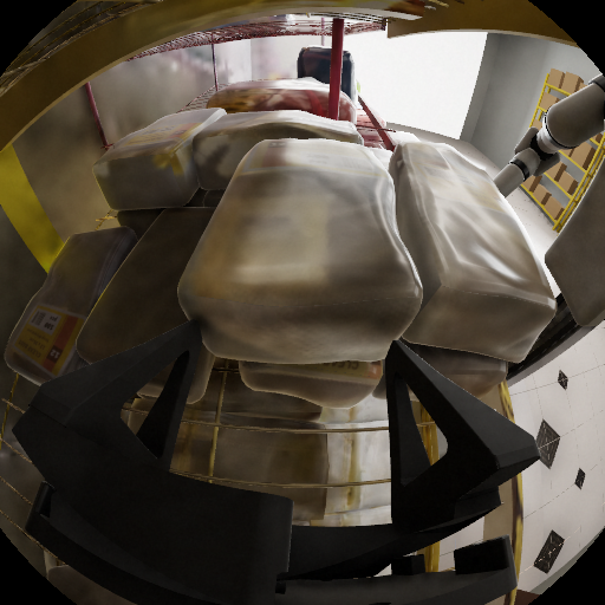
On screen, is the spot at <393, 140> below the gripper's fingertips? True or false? False.
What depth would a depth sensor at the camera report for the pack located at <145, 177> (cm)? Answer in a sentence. I'd say 20.7 centimetres.
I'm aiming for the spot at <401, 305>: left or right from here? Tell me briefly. The spot at <401, 305>? right.
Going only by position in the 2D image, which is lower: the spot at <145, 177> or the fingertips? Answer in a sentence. In the 2D image, the fingertips appear lower than the spot at <145, 177>.
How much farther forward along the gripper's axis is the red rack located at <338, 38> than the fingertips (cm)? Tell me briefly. 33.3 centimetres or so.
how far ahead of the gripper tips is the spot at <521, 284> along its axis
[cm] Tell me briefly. 2.3 centimetres.
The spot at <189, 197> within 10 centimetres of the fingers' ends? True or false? false
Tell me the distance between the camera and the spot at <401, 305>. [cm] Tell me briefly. Roughly 10.8 centimetres.
